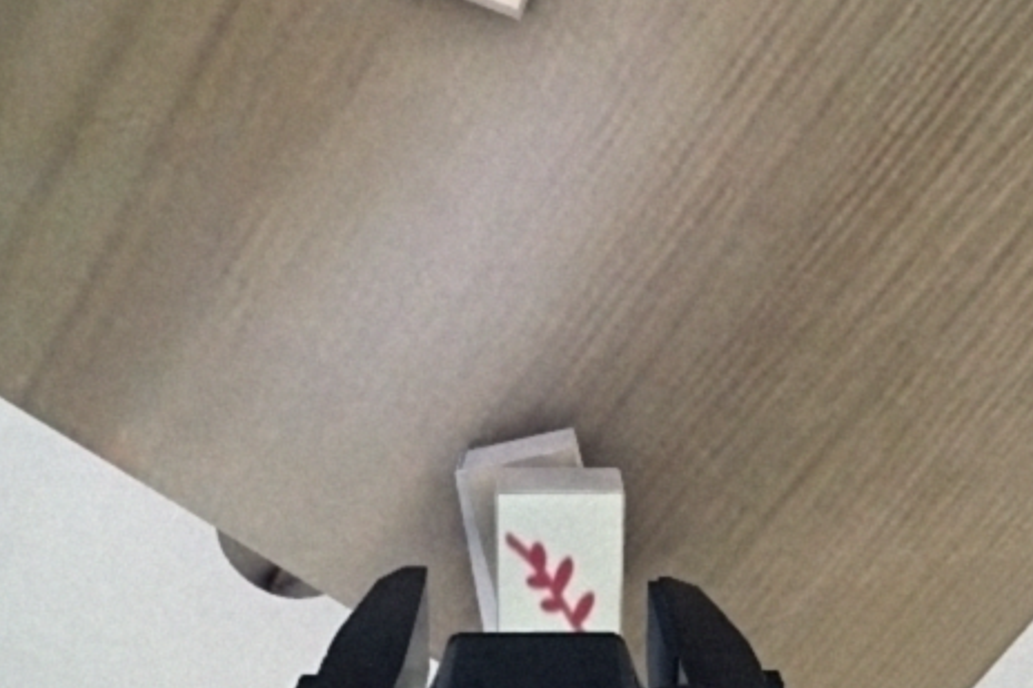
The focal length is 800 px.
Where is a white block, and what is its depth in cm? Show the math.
Pixel: (546, 586)
Edge pixels: (497, 551), (622, 551)
Size in pixels = 622 - 497 = 125 px
Physical size: about 2.9 cm
Depth = focal length * physical size / size in pixels = 800 * 2.9 / 125 = 18.6 cm
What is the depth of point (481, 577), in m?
0.220
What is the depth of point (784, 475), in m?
0.229
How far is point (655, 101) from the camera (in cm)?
20.8
